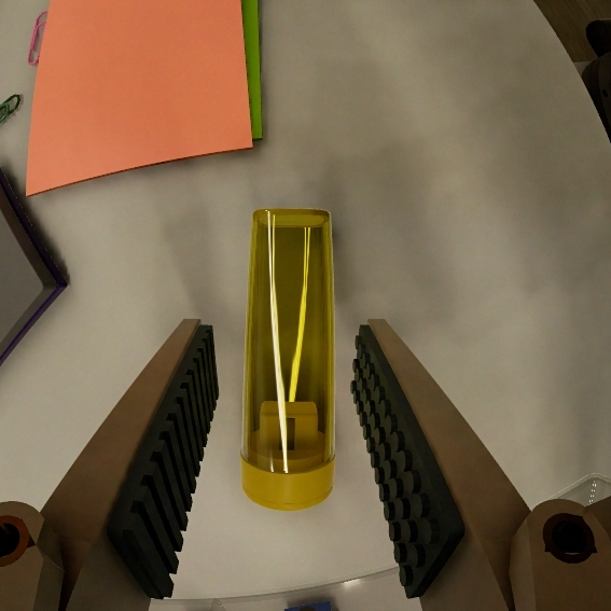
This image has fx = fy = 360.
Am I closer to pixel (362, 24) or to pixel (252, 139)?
Between pixel (362, 24) and pixel (252, 139), the closer to the fingers is pixel (252, 139).
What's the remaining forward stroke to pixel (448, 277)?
The along-axis distance from the fingertips to pixel (448, 277) works out to 26mm.
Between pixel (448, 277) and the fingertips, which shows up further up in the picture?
Pixel (448, 277) is further up in the picture.
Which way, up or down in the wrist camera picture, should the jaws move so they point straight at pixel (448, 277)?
In the camera picture, the jaws need to travel toward pixel (448, 277) by going up.
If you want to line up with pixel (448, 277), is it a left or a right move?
With the gripper as reference, pixel (448, 277) sits to the right.
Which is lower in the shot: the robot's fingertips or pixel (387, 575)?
In the shot, pixel (387, 575) appears lower than the robot's fingertips.
